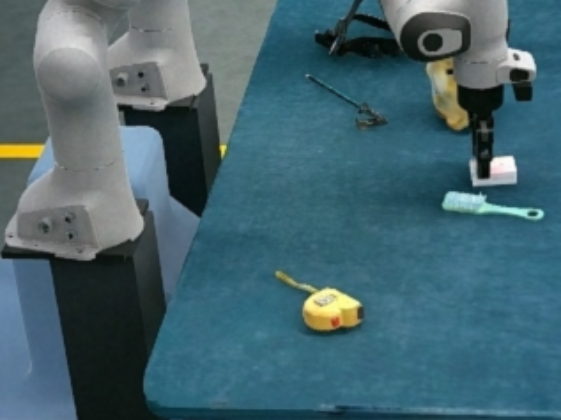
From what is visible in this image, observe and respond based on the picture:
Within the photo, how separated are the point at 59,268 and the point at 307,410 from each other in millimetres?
597

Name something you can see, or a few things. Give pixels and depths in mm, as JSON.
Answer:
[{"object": "light green brush", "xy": [469, 206], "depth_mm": 2870}, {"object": "small white box", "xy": [501, 176], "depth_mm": 2931}, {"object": "black head strap", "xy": [333, 39], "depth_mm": 3389}, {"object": "tape measure", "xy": [331, 307], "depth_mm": 2610}]

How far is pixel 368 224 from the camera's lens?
2870 millimetres

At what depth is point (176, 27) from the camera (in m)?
3.228

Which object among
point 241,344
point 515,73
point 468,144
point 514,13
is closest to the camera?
point 241,344

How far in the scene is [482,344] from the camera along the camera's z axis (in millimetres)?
2562

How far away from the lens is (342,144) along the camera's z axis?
122.15 inches

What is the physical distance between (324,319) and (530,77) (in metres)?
0.545

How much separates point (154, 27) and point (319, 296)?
0.786 metres

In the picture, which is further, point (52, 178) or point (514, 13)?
point (514, 13)

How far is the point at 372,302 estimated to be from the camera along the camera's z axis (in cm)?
267.8

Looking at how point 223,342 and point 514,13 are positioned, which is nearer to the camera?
point 223,342

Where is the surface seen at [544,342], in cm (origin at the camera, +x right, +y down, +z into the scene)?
(37.7, 19.0, 255.3)

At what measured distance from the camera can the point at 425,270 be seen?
2.741 m

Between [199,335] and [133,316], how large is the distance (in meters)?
0.296

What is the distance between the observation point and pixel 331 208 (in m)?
2.922

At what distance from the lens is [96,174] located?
2805 mm

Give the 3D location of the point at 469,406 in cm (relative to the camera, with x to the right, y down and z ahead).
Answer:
(25.8, 26.8, 244.1)
